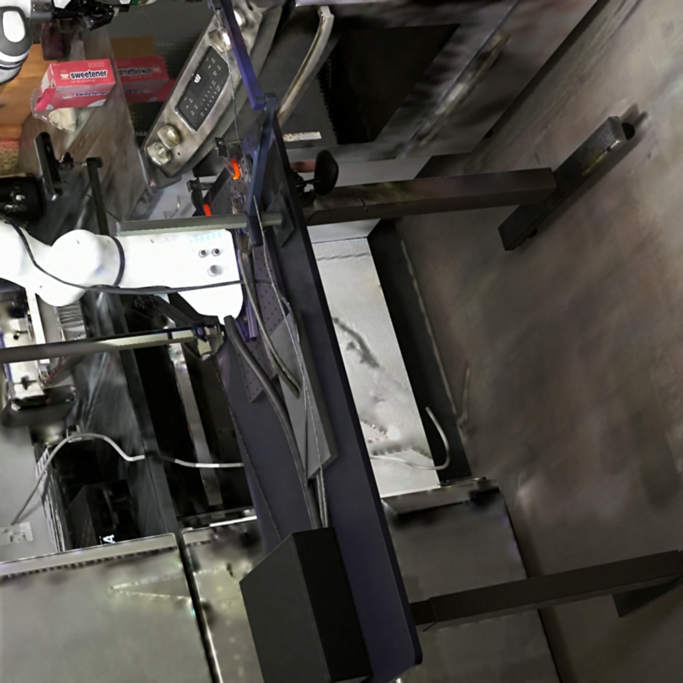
I want to know how far the pink sweetener box at pixel column 99, row 81 is from the camera. Answer in cm. Estimated at 477 centimetres.
Report the depth value at the spot at pixel column 80, row 212. Answer in cm. Roughly 517 centimetres from the viewpoint.
Depth of the spot at pixel column 640, row 419 from the viewer in cm? Roughly 455 centimetres from the viewpoint.
Camera distance of the spot at pixel column 243, row 515 in cm? About 506 centimetres.
Give me the range from the camera to the spot at pixel column 291, row 506. Answer in cm. Roughly 418 centimetres.
Depth-wise, the spot at pixel column 553, row 494 or the spot at pixel column 306, row 397: which comes first? That's the spot at pixel column 306, row 397.
How far is the pink sweetener box at pixel column 99, row 81 away from the spot at pixel column 553, row 494 in cm? Best guess: 152 centimetres.
What's the as-the-crow-flies distance from the spot at pixel column 563, row 510 to the spot at pixel column 640, row 419 in cm? Around 46 centimetres.
